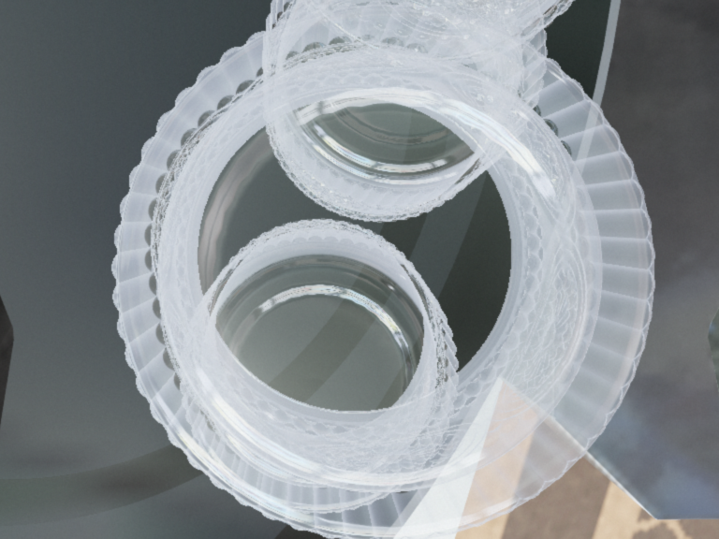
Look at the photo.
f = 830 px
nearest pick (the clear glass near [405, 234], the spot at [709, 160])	the clear glass near [405, 234]
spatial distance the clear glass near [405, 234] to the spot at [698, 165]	44.1 centimetres
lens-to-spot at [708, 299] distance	49.7 centimetres
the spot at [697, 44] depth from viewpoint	49.0 centimetres
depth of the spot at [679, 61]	49.0 centimetres
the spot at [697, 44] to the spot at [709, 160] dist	6.8 centimetres
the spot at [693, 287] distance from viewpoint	49.7 centimetres
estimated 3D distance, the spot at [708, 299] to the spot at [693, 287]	1.1 centimetres
